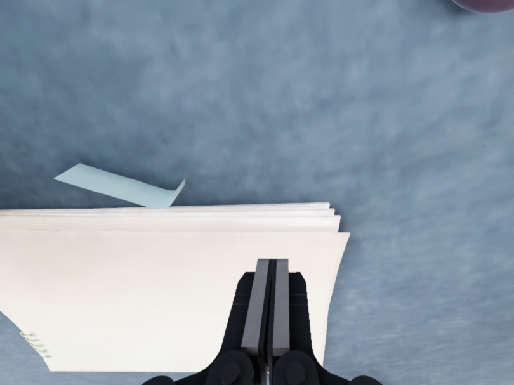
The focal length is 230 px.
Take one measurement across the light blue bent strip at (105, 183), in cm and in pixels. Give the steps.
Actual span ≈ 6.8 cm
Edge pixels: (55, 176), (177, 194)
Apparent span = √((177 − 55)² + (194 − 176)²) = 123 px
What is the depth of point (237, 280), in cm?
18.3
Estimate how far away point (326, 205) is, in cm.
16.0
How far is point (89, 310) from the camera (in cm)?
20.3
